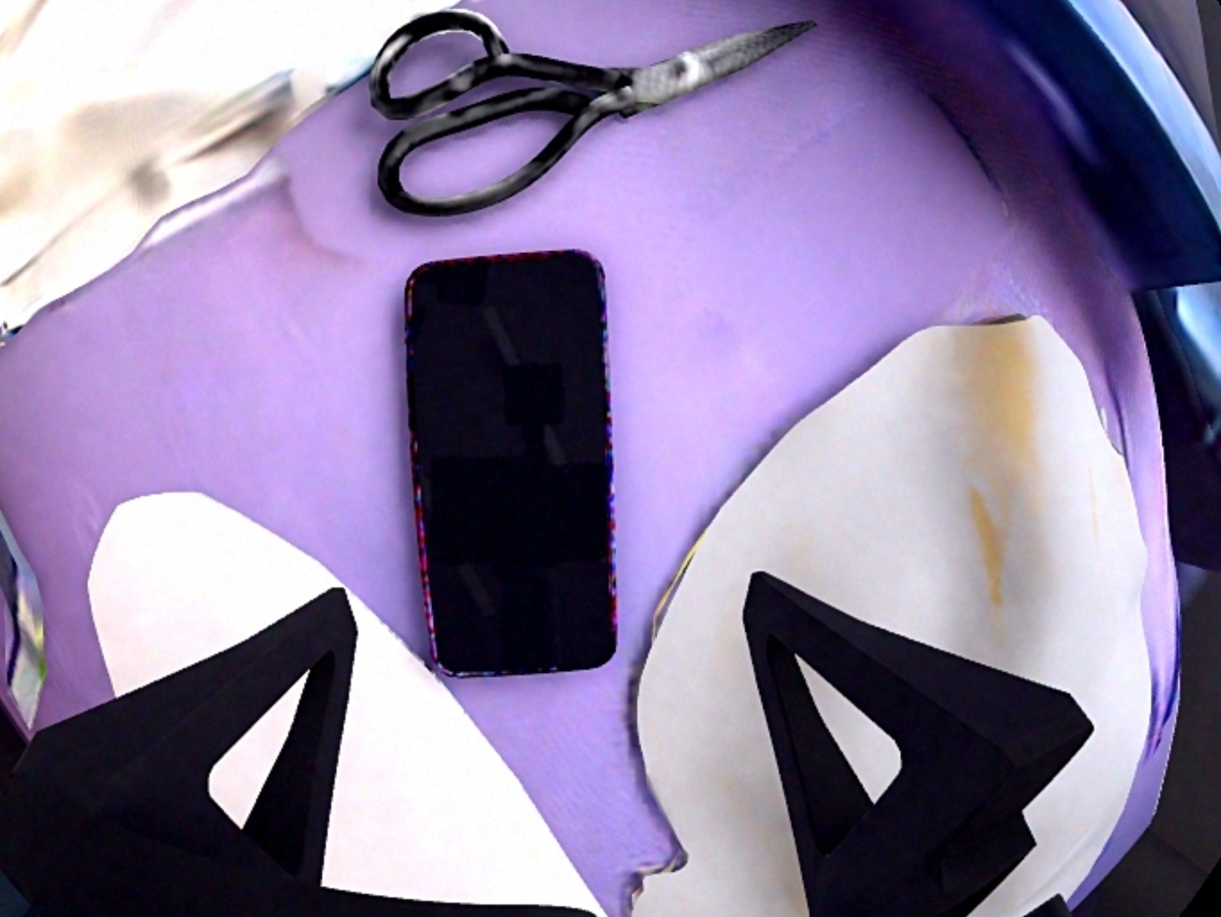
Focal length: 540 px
The width across the black phone works out to 7 centimetres.
Along the camera's viewing axis, the grey fabric strip is 19 centimetres out.
In camera coordinates, the black phone has a depth of 19 centimetres.
